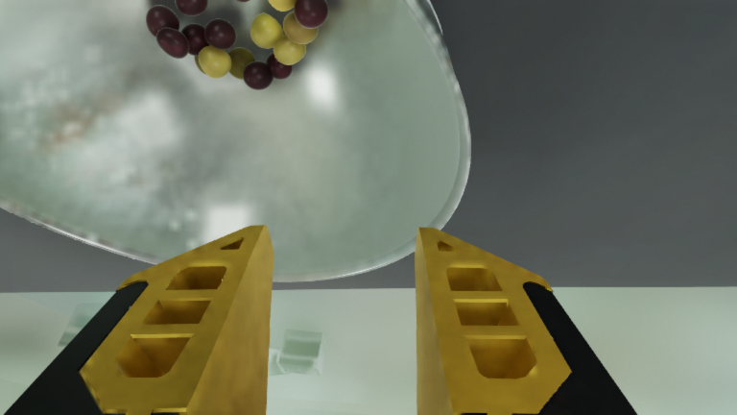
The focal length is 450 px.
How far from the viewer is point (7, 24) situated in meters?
0.182

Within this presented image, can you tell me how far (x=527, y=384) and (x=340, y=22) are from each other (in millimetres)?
171

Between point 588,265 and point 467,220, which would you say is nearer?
point 467,220

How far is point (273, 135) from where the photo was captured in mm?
246

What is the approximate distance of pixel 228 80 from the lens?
9.31 inches

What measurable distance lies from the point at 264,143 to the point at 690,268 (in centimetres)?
34.9

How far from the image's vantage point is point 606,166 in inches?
10.59

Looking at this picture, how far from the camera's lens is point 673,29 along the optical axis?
19.0 cm

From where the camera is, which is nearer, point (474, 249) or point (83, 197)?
point (474, 249)

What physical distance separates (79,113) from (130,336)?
0.603 feet

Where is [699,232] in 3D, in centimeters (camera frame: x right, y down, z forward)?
(23.5, 1.8, 31.8)

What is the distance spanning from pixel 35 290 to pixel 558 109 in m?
0.701

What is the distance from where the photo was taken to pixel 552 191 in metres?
0.296

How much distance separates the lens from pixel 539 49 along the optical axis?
206 mm

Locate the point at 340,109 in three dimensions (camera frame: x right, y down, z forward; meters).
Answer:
(-0.014, -0.049, 0.225)

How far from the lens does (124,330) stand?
8.1 cm

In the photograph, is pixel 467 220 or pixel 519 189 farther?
pixel 467 220
